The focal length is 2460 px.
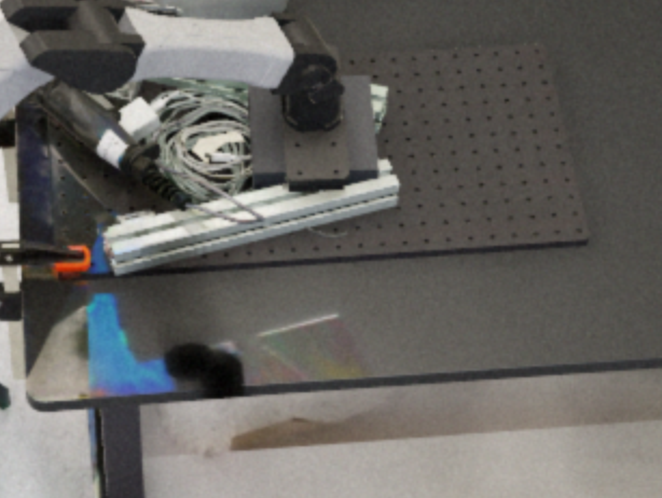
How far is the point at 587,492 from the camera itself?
3.418 meters

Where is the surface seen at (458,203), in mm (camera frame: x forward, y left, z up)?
(2805, -145, 52)

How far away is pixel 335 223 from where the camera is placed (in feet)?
9.120

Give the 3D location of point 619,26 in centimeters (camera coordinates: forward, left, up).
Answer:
(300.3, -35.4, 27.2)

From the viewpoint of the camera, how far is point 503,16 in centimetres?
300.6

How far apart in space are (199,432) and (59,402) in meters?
0.837

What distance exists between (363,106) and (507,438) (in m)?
0.816

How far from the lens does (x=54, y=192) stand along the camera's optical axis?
2.789 metres

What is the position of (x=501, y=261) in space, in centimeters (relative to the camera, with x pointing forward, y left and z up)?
(277.3, -19.2, -1.5)

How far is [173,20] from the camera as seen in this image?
2571 mm

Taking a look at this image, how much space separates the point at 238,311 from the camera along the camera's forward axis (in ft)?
8.908

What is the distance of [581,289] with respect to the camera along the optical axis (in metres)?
2.754

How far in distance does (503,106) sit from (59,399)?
0.649 m

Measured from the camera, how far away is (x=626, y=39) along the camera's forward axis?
9.812ft

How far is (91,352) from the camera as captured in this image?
2.672 meters
